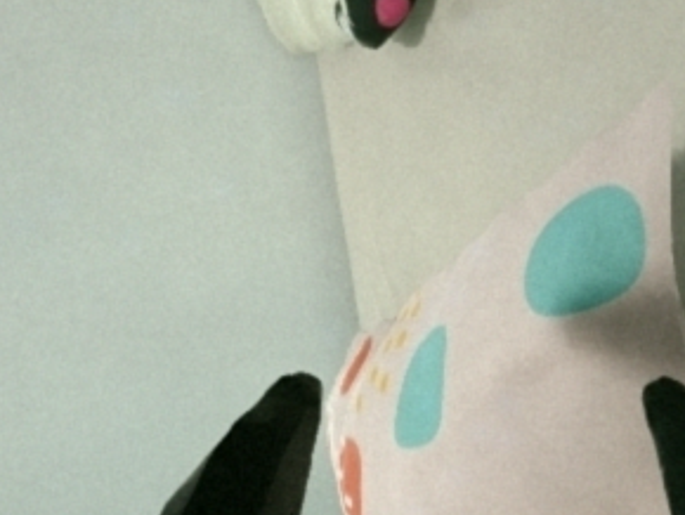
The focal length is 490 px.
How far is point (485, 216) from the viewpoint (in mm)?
399

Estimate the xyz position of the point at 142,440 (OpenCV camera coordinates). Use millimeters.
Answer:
(-405, 415, 1123)

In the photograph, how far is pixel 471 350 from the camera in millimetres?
175

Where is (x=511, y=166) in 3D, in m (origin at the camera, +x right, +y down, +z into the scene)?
(0.124, -0.059, 0.347)

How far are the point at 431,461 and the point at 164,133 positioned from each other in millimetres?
860

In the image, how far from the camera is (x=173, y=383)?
109.6 cm

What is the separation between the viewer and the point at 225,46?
36.77 inches

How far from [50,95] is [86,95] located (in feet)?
0.14

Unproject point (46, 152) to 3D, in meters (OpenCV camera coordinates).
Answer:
(-0.417, -0.129, 0.937)

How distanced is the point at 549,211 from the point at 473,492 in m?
0.11

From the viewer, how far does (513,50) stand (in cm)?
32.6

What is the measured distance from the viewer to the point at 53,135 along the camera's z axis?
3.057ft

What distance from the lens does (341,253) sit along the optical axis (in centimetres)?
107.7

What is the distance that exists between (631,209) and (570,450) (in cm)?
8.2

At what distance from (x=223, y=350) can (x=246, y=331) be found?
0.06 metres

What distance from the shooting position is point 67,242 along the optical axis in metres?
0.98

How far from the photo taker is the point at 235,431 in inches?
3.44
